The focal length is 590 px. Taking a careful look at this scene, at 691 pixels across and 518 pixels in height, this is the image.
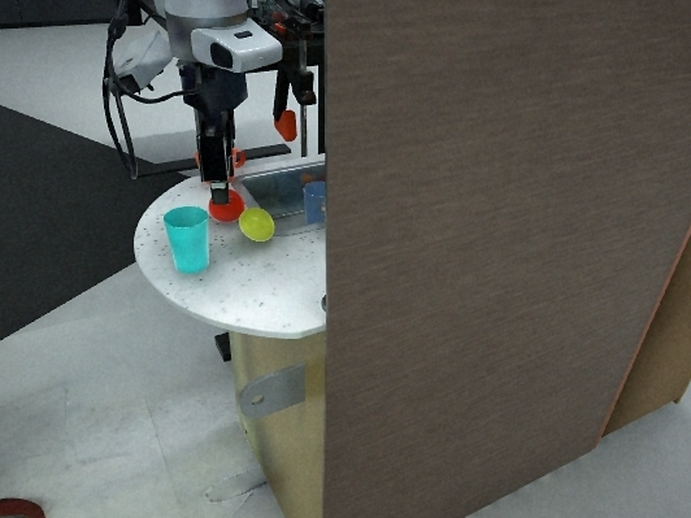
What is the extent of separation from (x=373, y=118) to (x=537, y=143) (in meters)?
0.214

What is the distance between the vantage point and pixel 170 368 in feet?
4.411

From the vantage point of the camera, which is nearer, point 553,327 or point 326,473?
point 326,473

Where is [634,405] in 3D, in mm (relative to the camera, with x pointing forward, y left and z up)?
(1194, -589, -299)

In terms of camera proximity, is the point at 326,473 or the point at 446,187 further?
the point at 326,473

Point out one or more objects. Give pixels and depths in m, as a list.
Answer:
- yellow lemon [256,226]: 0.726 m
- teal cup [179,233]: 0.655 m

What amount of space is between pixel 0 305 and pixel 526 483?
1305 millimetres

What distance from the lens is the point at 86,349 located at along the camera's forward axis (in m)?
1.382

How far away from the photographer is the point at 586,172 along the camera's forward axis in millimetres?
698

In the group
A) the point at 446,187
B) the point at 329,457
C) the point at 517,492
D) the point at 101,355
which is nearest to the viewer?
the point at 446,187

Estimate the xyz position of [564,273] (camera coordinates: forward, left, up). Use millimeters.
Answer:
(791, -294, -19)

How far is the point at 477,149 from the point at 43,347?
1.191m

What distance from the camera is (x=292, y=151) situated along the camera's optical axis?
233.4 cm

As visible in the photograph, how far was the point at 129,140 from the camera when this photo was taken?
0.576m

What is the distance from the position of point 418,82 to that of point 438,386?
16.84 inches

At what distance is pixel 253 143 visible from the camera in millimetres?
2378

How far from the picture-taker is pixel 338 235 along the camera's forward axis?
565 mm

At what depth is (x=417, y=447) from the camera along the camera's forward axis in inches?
33.40
